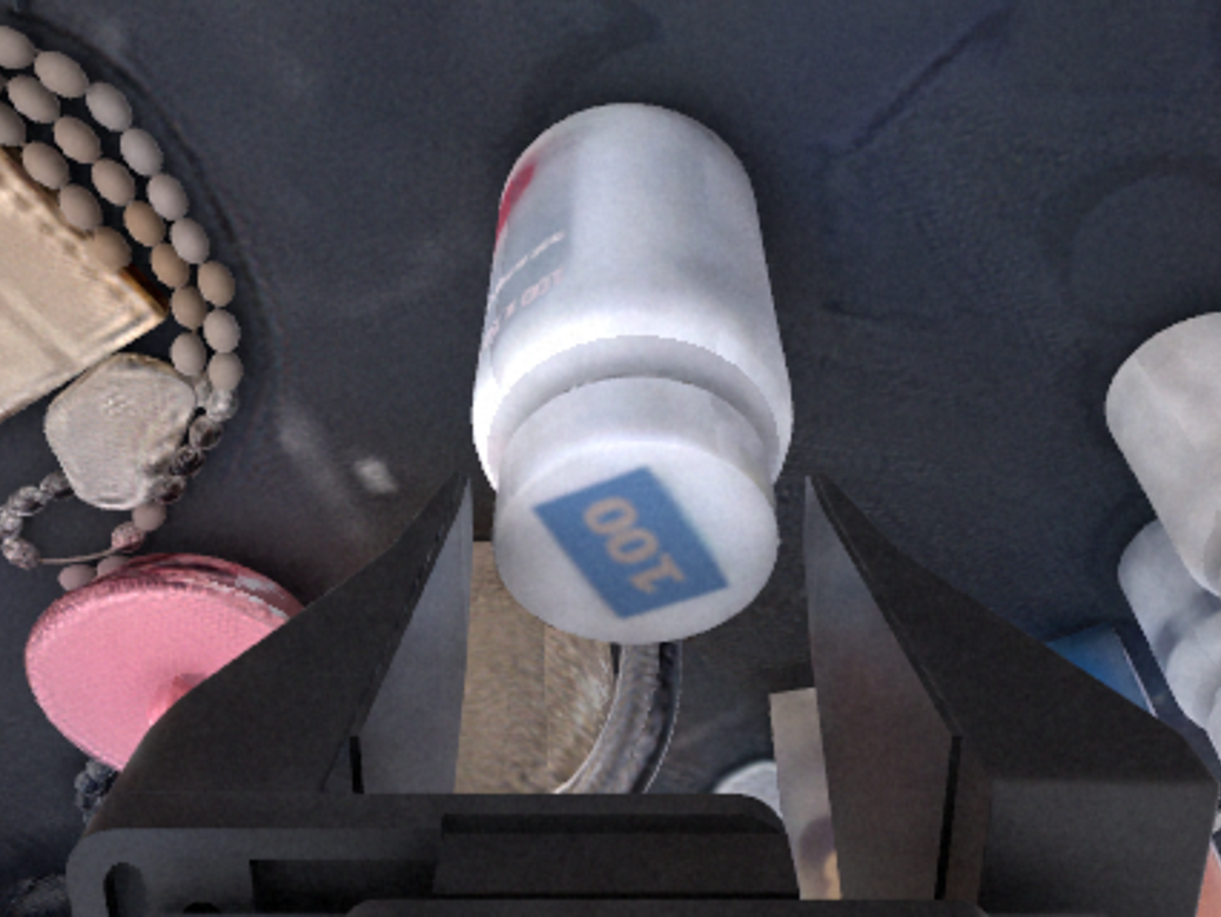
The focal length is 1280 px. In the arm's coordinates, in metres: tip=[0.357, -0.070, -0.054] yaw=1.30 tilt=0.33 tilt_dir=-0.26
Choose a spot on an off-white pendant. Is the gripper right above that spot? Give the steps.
Off-white pendant: pixel (118, 439)
Going straight down, the gripper lands at: (637, 479)
Gap right in the picture ≈ -0.110 m
Gap up in the picture ≈ -0.048 m, ignoring height (the point only appears above the landing spot because of the viewpoint)
Picture right, in the arm's axes = (cos(yaw), sin(yaw)) = (cos(1.30), sin(1.30)) = (0.267, 0.964)
Picture up, in the arm's axes = (-sin(yaw), cos(yaw)) = (-0.964, 0.267)
Move = gap right × picture right + gap up × picture up = -0.110 × (0.267, 0.964) + (-0.048) × (-0.964, 0.267) = (0.017, -0.119) m
Goal = tip + move = (0.357, -0.070) + (0.017, -0.119) = (0.374, -0.189) m
Distance to move = √(0.017² + (-0.119)²) = 0.120 m
Lined up (within 0.02 m)? 0.120 ≥ 0.02, so no
